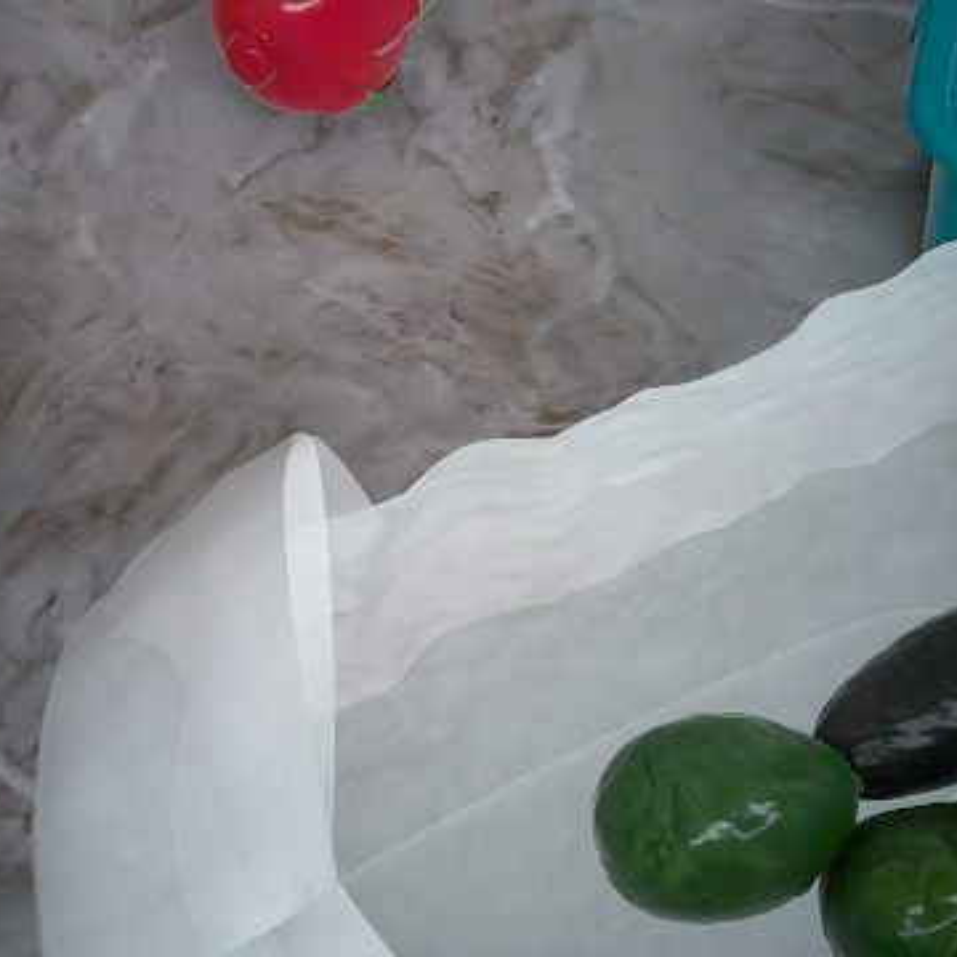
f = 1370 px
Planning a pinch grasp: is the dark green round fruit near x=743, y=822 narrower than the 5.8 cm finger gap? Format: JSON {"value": false}
